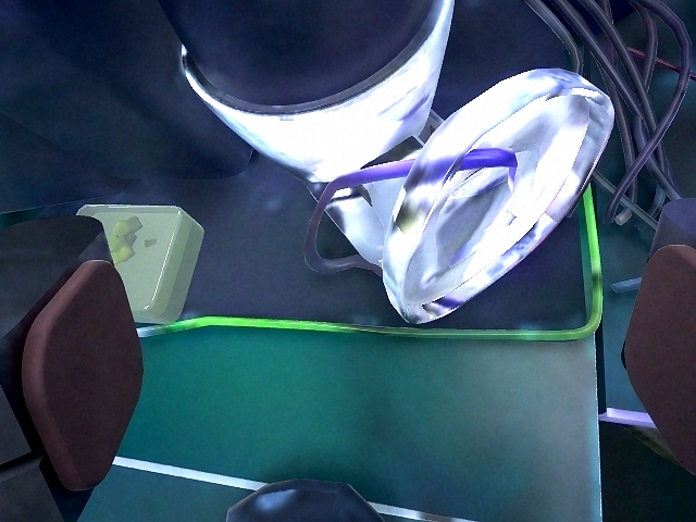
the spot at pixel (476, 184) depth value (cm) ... 16.2
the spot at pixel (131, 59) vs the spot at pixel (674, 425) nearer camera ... spot at pixel (674, 425)
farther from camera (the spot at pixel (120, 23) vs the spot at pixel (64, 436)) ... spot at pixel (120, 23)
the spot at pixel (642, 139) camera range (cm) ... 20.3
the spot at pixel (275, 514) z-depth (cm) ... 17.5
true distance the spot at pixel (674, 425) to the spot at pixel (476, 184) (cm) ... 10.0
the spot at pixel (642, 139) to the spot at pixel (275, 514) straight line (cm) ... 20.9
